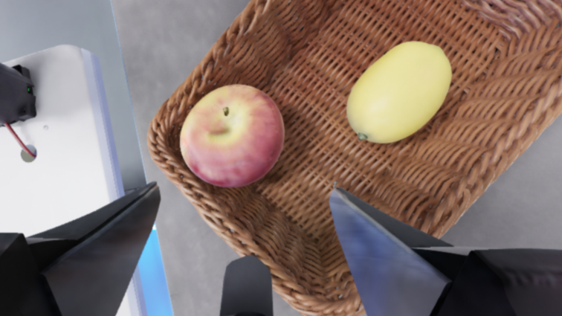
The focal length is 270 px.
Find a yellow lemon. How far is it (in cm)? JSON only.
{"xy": [403, 94], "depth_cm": 17.0}
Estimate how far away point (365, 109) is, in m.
0.180
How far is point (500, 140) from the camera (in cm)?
16.7
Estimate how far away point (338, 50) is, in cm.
23.1
